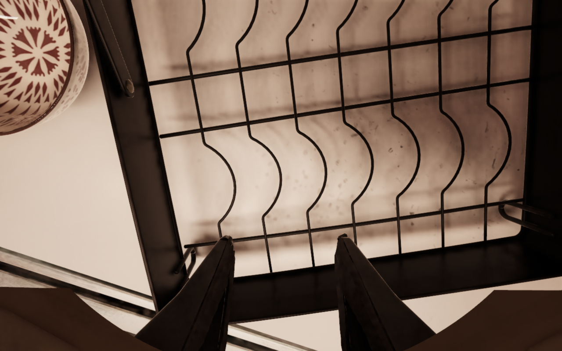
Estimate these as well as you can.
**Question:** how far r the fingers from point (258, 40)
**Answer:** approx. 0.173 m

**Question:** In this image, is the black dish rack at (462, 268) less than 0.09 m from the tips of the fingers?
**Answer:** no

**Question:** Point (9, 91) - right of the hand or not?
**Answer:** no

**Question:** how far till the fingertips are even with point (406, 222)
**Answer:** approx. 0.104 m

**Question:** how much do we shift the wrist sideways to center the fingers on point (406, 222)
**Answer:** 0.110 m right

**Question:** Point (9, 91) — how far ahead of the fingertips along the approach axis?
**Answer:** approx. 0.128 m

